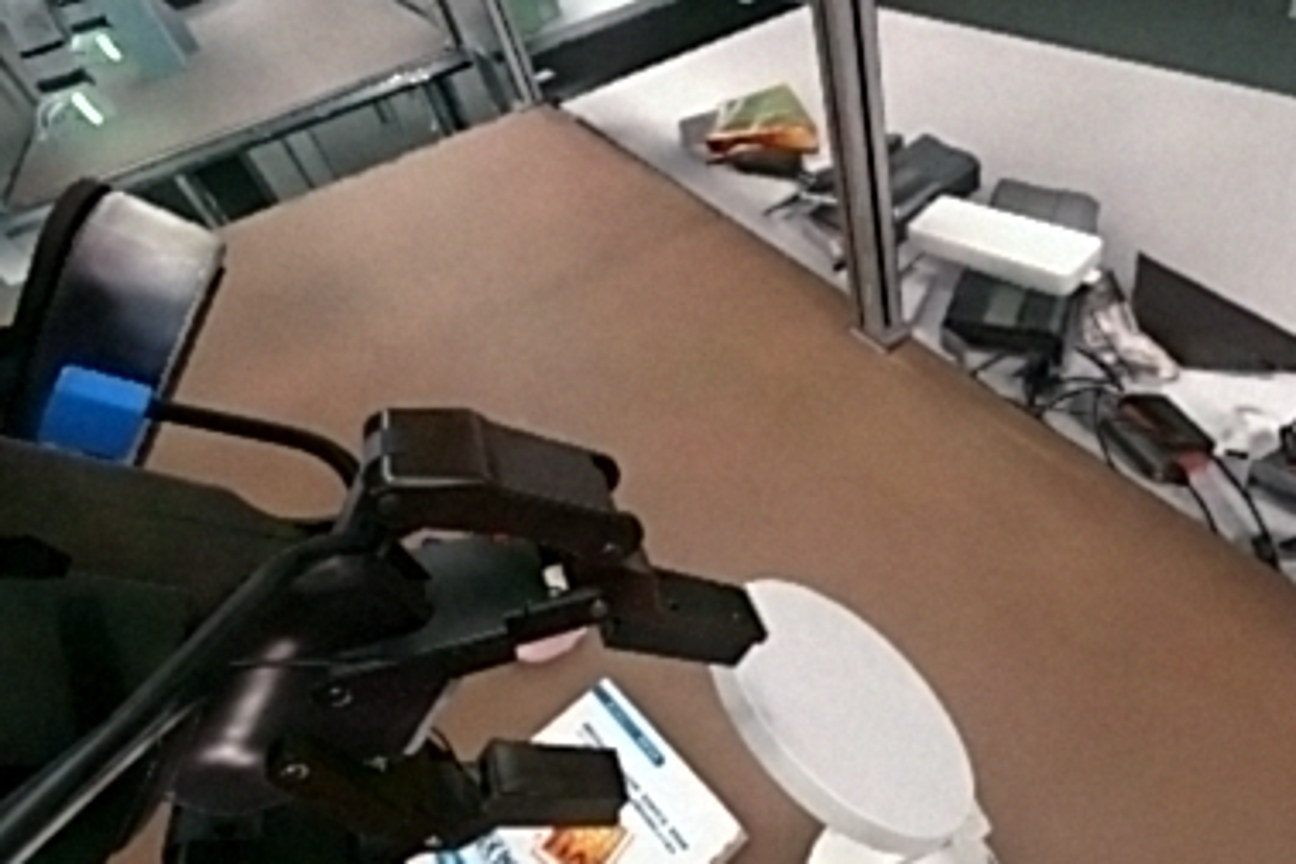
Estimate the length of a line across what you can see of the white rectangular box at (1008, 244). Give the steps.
Real size ≈ 22.2 cm
Opposite edges: (916, 217), (1099, 272)
Size in pixels = sqrt((1099 - 916)^2 + (272 - 217)^2) = 191 px
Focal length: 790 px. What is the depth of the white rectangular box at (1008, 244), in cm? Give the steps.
Distance = focal length * real size / size in pixels = 790 * 22.2 / 191 = 91.8 cm
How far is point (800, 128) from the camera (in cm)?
133.2
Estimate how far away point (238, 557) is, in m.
0.153
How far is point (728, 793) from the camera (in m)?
0.553
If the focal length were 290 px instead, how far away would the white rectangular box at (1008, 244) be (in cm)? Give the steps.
Distance = focal length * real size / size in pixels = 290 * 22.2 / 191 = 33.7 cm
